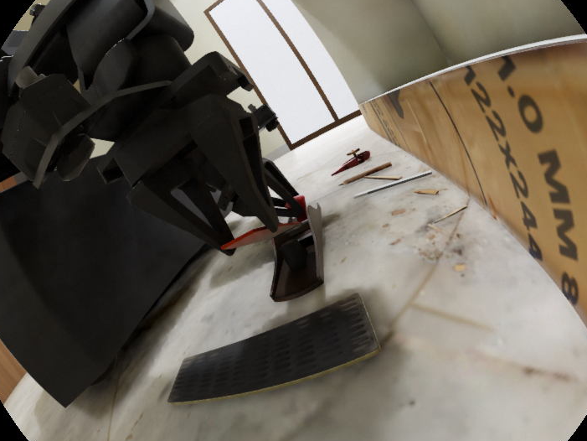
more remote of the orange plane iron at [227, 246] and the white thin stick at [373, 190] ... The white thin stick
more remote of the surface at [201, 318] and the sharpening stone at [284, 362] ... The surface at [201, 318]
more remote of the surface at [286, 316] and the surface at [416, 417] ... The surface at [286, 316]
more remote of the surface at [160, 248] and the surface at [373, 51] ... The surface at [373, 51]
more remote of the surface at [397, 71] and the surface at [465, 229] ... The surface at [397, 71]
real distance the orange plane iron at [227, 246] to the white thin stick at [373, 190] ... 21.6 cm
